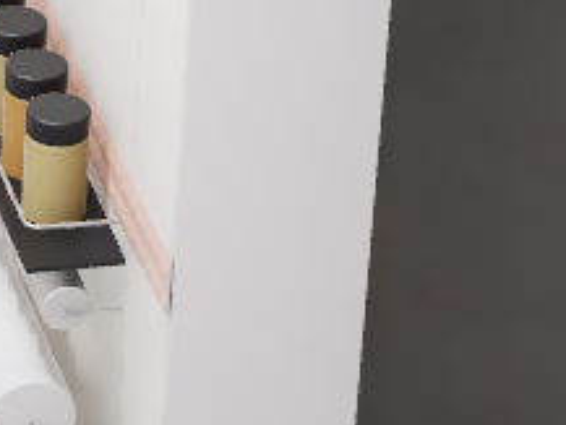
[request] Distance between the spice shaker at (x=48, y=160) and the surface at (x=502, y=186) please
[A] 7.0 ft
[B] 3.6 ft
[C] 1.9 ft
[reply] B
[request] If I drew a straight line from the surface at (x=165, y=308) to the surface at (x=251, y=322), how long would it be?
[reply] 0.2 ft
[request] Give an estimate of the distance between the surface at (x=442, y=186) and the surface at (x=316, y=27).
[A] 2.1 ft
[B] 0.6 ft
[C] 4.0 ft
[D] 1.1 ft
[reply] C
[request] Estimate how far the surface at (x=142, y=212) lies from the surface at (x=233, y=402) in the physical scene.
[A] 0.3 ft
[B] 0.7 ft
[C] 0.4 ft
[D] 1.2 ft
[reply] C
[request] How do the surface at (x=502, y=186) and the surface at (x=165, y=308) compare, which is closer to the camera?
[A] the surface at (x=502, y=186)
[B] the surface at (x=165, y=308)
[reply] B
